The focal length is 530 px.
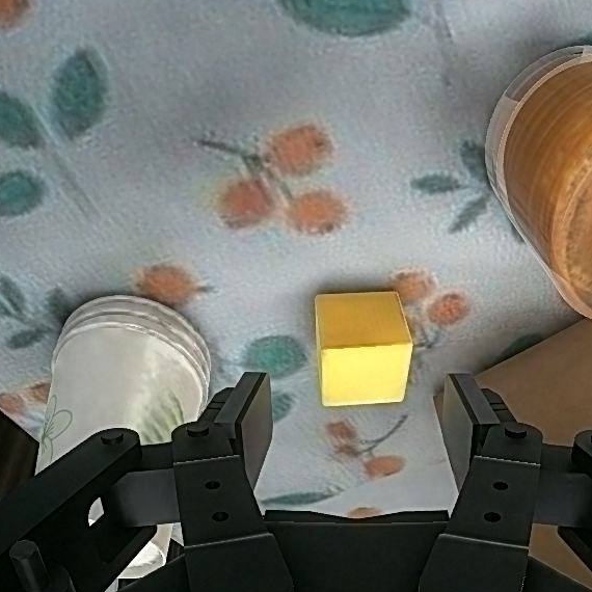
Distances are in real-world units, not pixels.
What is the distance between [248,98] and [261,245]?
6.1cm

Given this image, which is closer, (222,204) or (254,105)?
(254,105)

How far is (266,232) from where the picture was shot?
0.207m

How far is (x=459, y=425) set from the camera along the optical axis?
0.411 ft

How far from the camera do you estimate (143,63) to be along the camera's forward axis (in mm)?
164

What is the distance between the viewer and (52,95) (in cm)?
16.8

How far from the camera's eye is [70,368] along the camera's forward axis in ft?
0.646

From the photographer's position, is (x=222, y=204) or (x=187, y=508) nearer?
(x=187, y=508)

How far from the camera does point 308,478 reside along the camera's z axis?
0.315 m

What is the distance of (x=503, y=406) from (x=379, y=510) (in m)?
0.251

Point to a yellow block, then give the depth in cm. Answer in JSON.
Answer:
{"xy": [359, 350], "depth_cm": 19.9}

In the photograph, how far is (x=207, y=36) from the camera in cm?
15.9

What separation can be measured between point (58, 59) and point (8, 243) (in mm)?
82

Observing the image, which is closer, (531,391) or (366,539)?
(366,539)

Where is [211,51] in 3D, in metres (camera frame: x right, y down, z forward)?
(-0.030, -0.081, 0.163)

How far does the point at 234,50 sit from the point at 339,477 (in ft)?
0.829

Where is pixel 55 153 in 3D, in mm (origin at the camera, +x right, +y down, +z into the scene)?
(-92, -53, 182)

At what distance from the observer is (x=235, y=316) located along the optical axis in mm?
233
